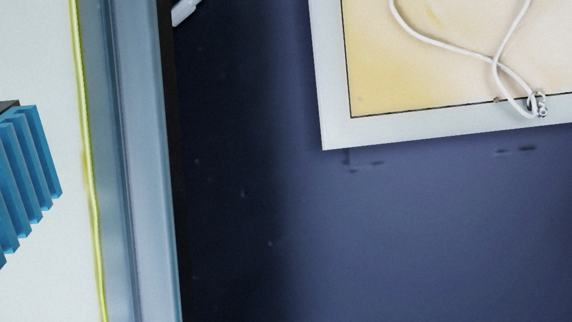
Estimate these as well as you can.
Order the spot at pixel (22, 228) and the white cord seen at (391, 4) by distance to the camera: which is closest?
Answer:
the spot at pixel (22, 228)
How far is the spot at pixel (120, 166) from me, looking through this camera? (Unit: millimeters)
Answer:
308mm
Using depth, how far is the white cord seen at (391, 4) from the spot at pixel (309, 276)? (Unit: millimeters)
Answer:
199mm
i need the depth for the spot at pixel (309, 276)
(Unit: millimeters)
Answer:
394mm
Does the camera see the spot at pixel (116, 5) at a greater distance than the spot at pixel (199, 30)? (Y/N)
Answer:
N
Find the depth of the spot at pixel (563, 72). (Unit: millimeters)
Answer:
353mm
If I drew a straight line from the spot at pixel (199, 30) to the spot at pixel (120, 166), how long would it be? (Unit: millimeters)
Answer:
112mm
